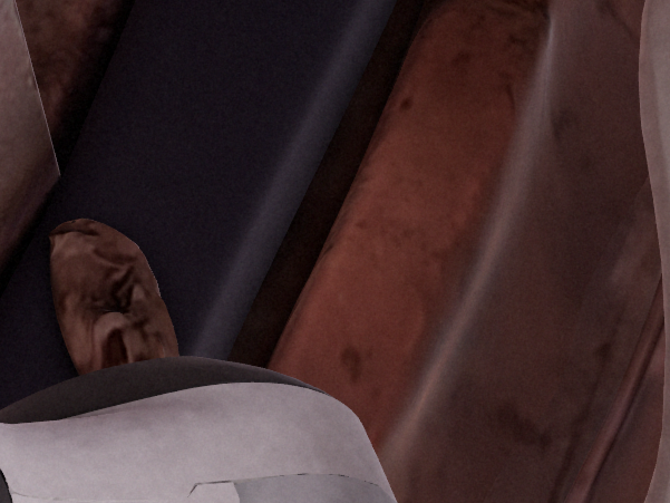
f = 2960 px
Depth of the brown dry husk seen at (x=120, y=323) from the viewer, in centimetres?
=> approx. 117.6 centimeters
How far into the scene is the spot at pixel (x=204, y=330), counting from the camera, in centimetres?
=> approx. 120.4 centimeters
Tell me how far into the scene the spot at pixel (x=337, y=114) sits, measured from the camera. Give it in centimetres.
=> approx. 127.6 centimeters
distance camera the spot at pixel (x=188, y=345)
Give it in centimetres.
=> approx. 119.9 centimeters
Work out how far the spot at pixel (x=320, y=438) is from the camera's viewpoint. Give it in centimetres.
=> approx. 71.1 centimeters
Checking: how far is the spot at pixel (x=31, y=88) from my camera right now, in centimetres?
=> approx. 118.9 centimeters
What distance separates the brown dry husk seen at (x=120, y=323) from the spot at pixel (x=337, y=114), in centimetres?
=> approx. 15.9 centimeters
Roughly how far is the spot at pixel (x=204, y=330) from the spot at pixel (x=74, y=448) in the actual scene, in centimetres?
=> approx. 52.8 centimeters
